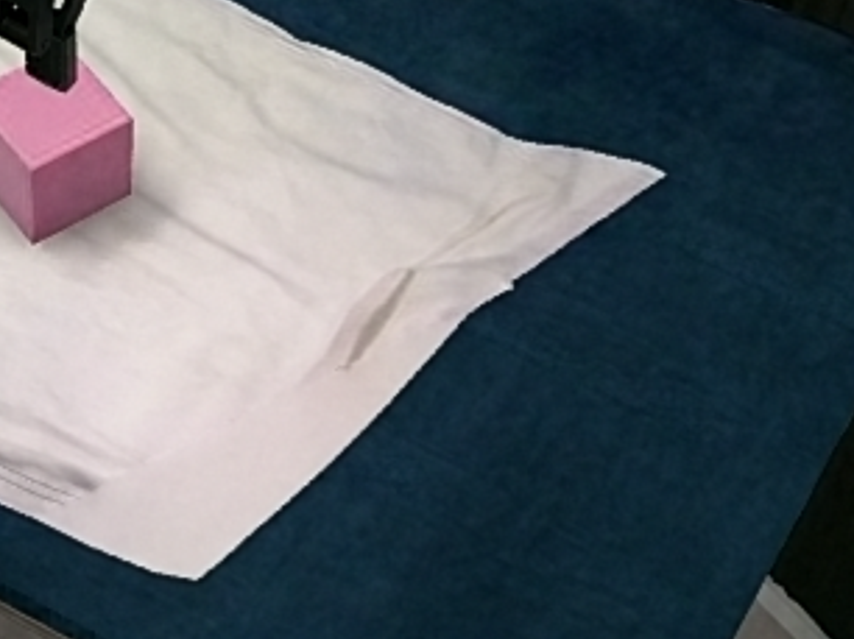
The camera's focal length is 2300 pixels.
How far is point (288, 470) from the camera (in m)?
1.260
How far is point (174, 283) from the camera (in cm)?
132.7
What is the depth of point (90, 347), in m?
1.299
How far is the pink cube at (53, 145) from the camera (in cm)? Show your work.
Real size ≈ 9.5 cm
Edges: (13, 69), (89, 214)
Size in the image = sqrt((89 - 13)^2 + (214 - 69)^2) = 164 px
Distance from the camera = focal length * real size / size in the image = 2300 * 9.5 / 164 = 133.2 cm
